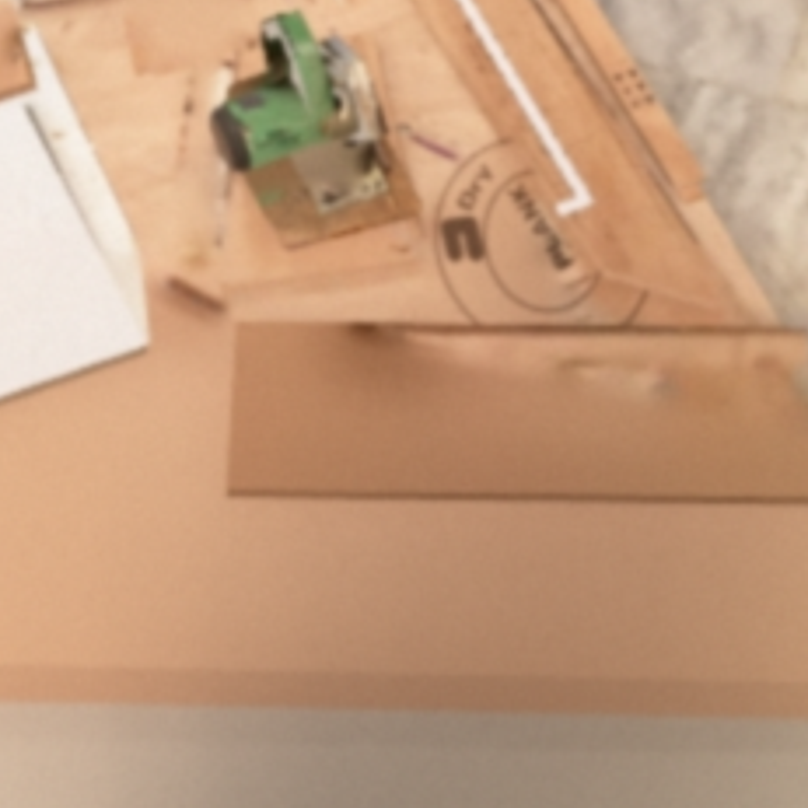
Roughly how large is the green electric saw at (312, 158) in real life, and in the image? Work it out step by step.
True size ≈ 28.7 cm
Edge pixels: (262, 33), (342, 234)
Apparent size = √((342 − 262)² + (234 − 33)²) = 216 px
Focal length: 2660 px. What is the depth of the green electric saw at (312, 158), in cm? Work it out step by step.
Distance from the camera = focal length × true size ÷ apparent size = 2660 × 28.7 ÷ 216 = 353.4 cm
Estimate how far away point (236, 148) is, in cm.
335.2
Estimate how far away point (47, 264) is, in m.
3.38
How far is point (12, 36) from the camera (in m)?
3.58
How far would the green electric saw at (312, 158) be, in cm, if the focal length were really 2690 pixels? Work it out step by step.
Distance from the camera = focal length × true size ÷ apparent size = 2690 × 28.7 ÷ 216 = 357.4 cm
